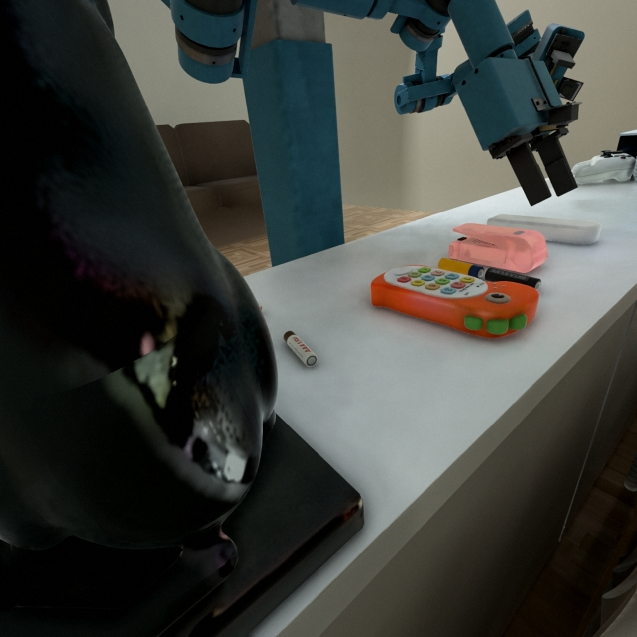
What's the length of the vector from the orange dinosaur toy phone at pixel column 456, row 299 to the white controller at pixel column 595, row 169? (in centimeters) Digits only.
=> 76.1
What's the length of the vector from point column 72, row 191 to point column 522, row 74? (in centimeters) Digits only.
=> 51.9
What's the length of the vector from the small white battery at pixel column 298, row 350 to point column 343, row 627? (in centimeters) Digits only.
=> 15.8
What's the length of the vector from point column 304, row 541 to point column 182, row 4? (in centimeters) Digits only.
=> 53.7
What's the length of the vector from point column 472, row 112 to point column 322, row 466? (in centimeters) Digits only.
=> 44.5
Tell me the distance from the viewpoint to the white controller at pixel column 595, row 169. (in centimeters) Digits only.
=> 78.0
